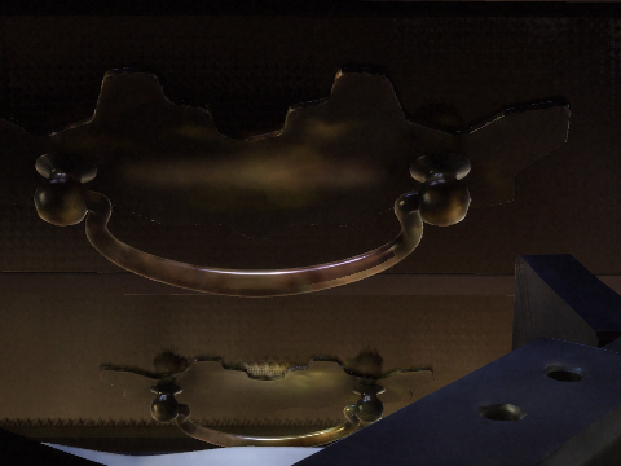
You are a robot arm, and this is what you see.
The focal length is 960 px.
the spot at (106,27) camera distance = 13 cm.
the spot at (396,224) range from camera = 18 cm.
depth reading for the spot at (582,220) = 18 cm.
the spot at (388,303) z distance from camera = 24 cm.
the spot at (83,155) camera range = 16 cm.
